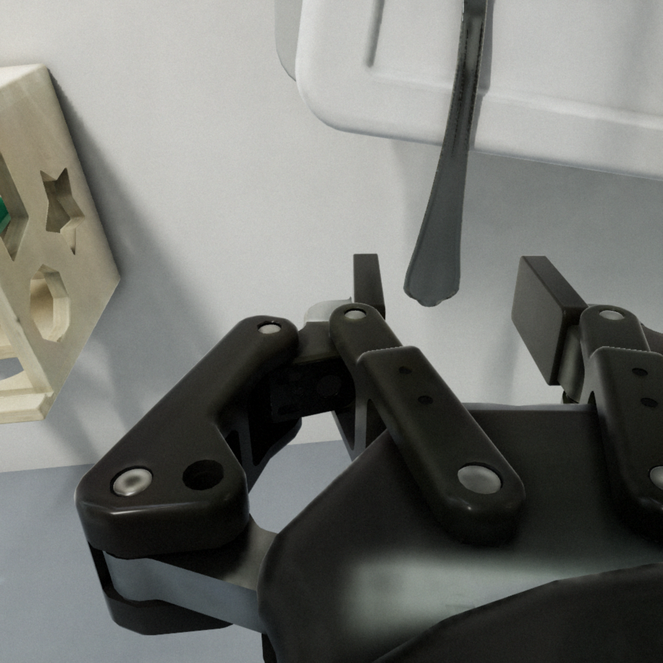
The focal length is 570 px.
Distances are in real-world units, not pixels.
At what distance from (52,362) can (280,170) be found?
0.574 feet

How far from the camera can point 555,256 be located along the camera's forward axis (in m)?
0.401

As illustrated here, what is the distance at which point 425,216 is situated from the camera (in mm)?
241

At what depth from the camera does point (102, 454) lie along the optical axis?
49.7 cm

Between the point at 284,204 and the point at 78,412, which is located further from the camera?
the point at 78,412

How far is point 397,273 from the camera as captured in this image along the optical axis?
0.404m

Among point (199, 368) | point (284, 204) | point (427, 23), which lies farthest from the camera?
point (284, 204)

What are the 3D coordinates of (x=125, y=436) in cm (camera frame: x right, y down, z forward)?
(-3.2, 1.6, 8.9)

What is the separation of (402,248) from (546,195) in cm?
10.0

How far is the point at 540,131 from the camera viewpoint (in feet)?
0.734

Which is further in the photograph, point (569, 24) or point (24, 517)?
point (24, 517)

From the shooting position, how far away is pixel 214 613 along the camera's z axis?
81 mm

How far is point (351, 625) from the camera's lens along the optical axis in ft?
0.208

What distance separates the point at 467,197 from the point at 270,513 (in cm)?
27.7

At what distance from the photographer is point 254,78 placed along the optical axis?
326mm

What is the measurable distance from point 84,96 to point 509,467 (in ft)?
1.116

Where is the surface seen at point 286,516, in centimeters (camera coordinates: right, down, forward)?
(-3.5, 14.3, 43.8)
